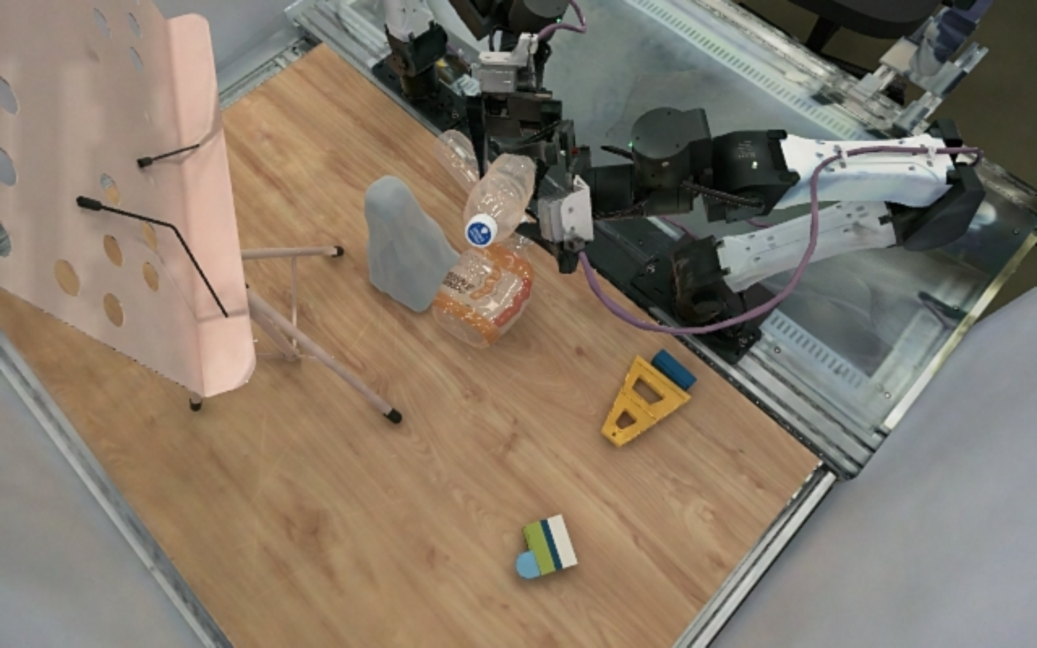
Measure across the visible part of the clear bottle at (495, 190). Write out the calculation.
Physical size ≈ 5.8 cm
Endpoints: (479, 180), (524, 208)
Size in pixels = √((524 − 479)² + (208 − 180)²) = 53 px
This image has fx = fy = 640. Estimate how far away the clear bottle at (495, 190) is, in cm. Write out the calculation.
Depth = focal length × physical size ÷ size in pixels = 640 × 5.8 ÷ 53 = 70.0 cm
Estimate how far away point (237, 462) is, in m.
0.887
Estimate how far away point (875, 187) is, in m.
0.663
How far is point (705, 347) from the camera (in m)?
0.949
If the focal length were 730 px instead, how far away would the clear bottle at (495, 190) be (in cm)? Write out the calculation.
Depth = focal length × physical size ÷ size in pixels = 730 × 5.8 ÷ 53 = 79.9 cm
